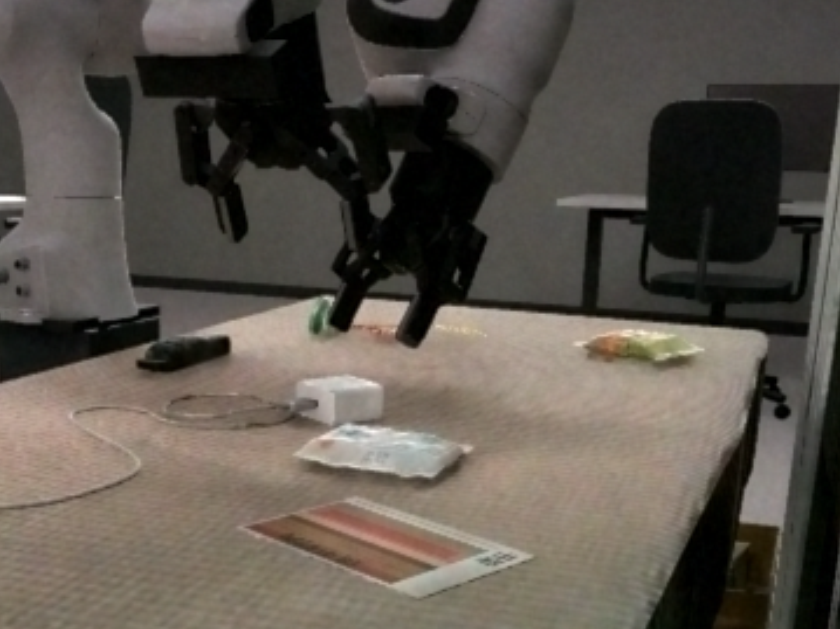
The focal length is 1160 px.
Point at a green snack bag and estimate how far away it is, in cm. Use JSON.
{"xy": [621, 347], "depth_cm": 120.5}
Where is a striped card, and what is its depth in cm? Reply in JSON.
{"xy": [408, 550], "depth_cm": 62.0}
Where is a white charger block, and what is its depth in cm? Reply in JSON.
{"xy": [340, 405], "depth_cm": 89.9}
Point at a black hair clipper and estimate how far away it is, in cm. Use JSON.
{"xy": [169, 361], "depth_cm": 108.0}
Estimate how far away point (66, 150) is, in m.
1.308
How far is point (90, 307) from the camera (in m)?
1.349
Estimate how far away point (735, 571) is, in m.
2.065
